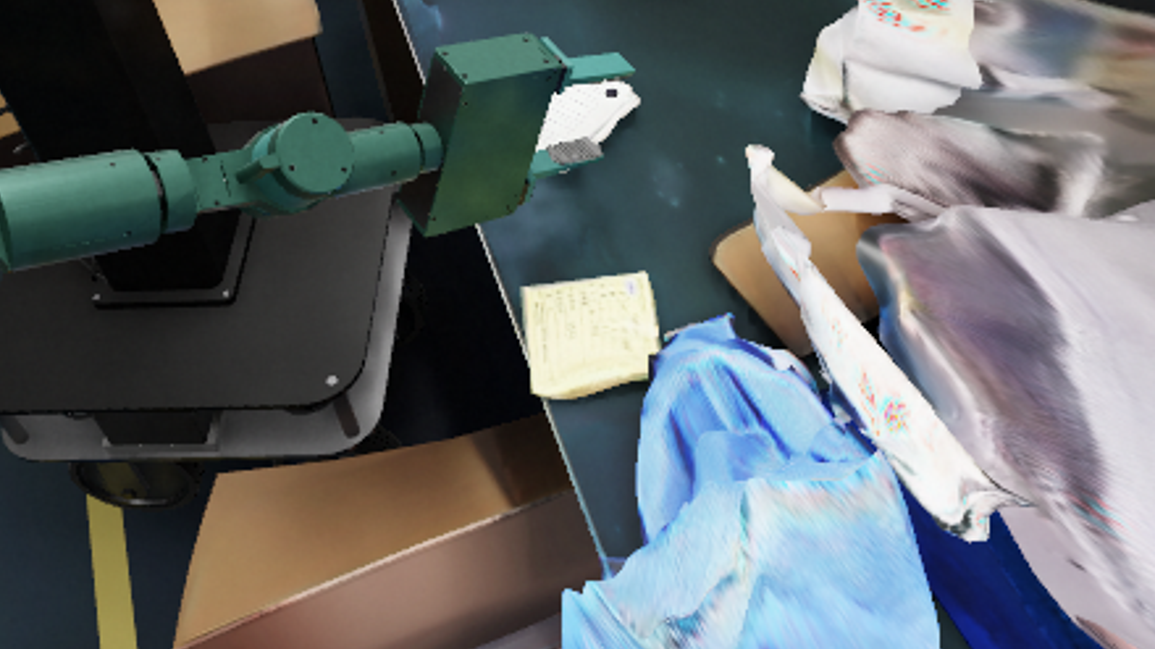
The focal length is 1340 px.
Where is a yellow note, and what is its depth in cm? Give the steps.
Position in the image: (568, 361)
Opposite edges: (528, 344), (658, 328)
Size in pixels = sqrt((658 - 528)^2 + (344 - 328)^2) = 131 px
Real size ≈ 10.6 cm
Depth = focal length * real size / size in pixels = 1340 * 10.6 / 131 = 108.4 cm
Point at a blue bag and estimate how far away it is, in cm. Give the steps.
Position in the image: (765, 508)
Opposite edges: (562, 613), (934, 613)
Size in pixels = 934 - 562 = 372 px
Real size ≈ 22.3 cm
Depth = focal length * real size / size in pixels = 1340 * 22.3 / 372 = 80.3 cm
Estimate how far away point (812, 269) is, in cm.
90.1
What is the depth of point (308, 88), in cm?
196.9
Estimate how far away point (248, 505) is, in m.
1.357
